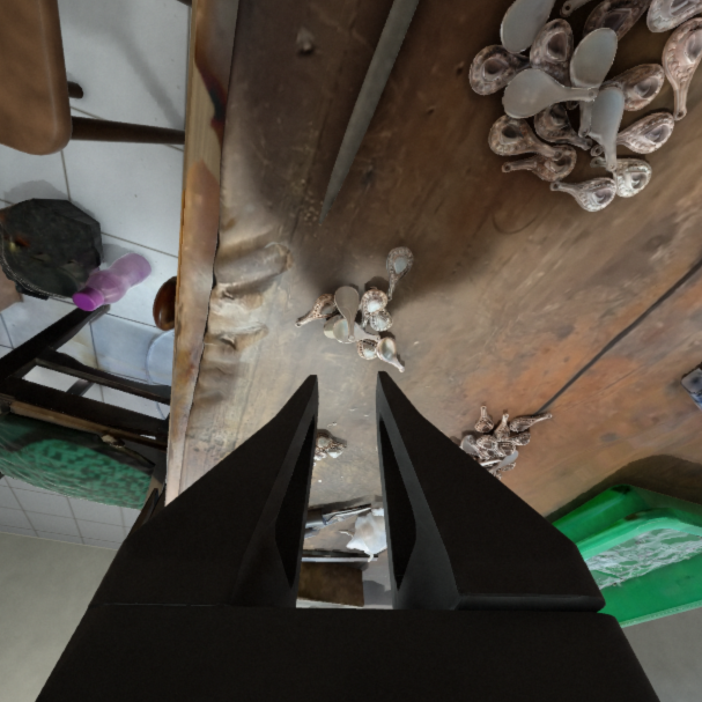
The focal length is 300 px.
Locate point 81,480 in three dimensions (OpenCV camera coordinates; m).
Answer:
(-0.724, 0.347, 0.817)

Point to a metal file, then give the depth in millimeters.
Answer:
(378, 78), 83 millimeters

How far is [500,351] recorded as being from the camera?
147 millimetres

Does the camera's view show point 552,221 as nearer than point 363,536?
Yes

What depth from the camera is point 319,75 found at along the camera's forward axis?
0.285ft

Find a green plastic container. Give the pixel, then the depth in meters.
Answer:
(591,527), 0.220 meters

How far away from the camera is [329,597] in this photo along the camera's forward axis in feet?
0.934

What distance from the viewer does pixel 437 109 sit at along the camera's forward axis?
3.60 inches

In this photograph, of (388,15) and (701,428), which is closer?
(388,15)

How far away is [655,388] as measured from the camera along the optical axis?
16.1 centimetres

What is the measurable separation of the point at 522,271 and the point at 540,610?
113 mm

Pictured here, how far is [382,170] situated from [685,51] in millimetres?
86

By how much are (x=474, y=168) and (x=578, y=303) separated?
0.076 metres

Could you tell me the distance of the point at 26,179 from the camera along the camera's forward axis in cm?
81.1

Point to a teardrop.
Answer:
(675, 49)

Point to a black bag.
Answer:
(65, 241)

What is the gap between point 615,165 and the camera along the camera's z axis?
0.314 feet

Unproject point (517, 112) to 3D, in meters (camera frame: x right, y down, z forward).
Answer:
(0.048, -0.070, 0.088)

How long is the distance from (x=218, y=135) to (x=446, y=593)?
17.1 cm

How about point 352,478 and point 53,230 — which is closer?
point 352,478

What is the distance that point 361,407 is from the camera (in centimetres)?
17.2
